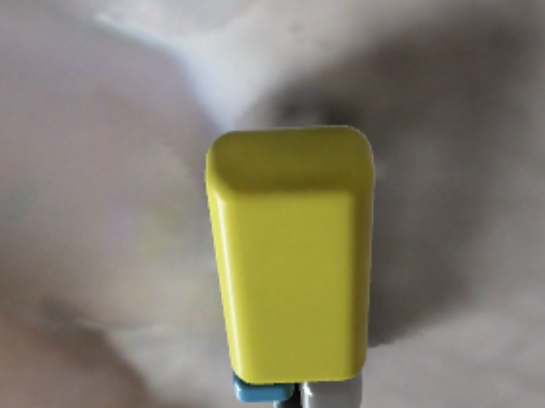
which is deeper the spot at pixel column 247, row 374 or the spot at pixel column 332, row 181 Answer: spot at pixel column 247, row 374
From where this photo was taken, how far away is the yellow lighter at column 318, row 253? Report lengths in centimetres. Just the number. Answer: 13.5
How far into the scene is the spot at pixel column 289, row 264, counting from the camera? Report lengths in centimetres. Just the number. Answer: 13.6
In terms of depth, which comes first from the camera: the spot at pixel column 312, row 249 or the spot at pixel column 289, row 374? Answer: spot at pixel column 312, row 249
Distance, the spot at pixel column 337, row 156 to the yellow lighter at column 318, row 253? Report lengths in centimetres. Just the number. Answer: 1.5
